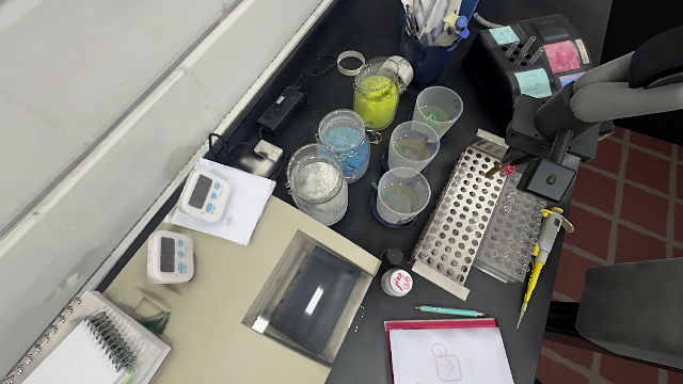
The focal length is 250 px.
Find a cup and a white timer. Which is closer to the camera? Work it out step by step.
Cup: at (408, 150), depth: about 55.6 cm
White timer: at (199, 200), depth: about 33.8 cm
Comparison: 33.8 < 55.6
Closer to the camera: white timer
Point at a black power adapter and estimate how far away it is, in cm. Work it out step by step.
Location: (271, 121)
Opposite edges: (265, 129), (297, 90)
Span in the image = sqrt((297 - 265)^2 + (129 - 90)^2) = 50 px
True span: about 13.7 cm
Distance from the camera = focal length * true span / span in the image = 250 * 13.7 / 50 = 68.5 cm
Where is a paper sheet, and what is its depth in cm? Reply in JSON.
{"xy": [239, 227], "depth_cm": 36.6}
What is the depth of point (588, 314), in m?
0.54
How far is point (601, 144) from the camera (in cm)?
164.8
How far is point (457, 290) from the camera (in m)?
0.41
